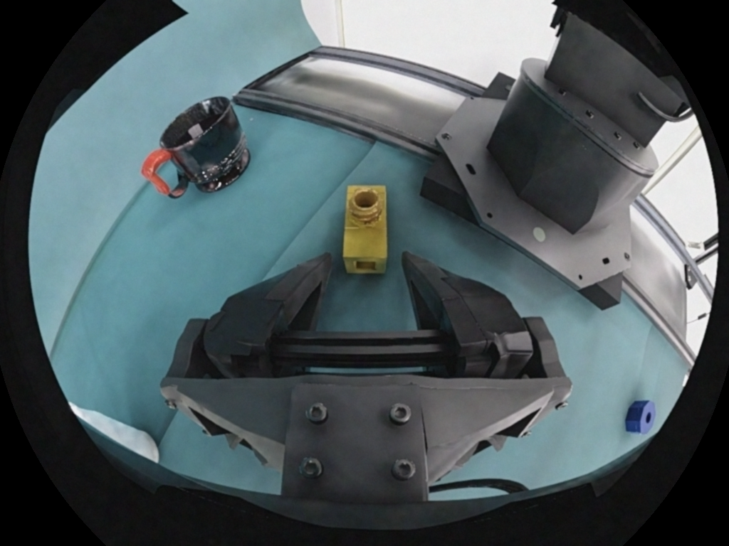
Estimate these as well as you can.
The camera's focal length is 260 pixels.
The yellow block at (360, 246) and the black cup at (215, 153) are 14.7 cm apart.
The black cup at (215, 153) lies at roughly 17.3 cm from the camera.
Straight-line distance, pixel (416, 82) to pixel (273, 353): 36.4 cm.
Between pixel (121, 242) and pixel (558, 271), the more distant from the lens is pixel (121, 242).
